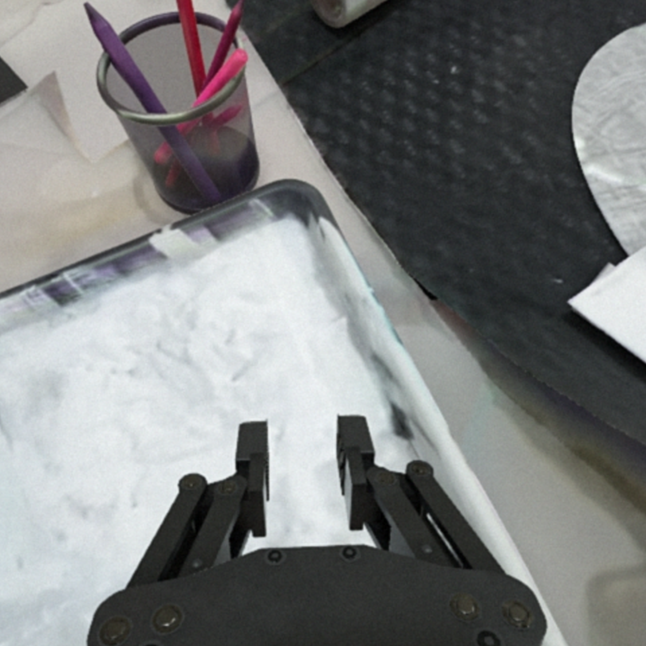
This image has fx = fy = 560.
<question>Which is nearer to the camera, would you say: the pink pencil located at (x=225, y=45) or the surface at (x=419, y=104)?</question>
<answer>The pink pencil located at (x=225, y=45).</answer>
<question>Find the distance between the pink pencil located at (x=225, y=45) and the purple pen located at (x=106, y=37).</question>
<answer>70 mm.</answer>
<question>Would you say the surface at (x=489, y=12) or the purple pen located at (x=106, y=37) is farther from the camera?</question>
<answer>The surface at (x=489, y=12).</answer>
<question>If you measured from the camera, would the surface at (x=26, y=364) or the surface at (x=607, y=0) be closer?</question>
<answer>The surface at (x=26, y=364).</answer>
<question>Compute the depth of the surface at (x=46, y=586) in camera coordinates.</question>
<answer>273 mm.</answer>
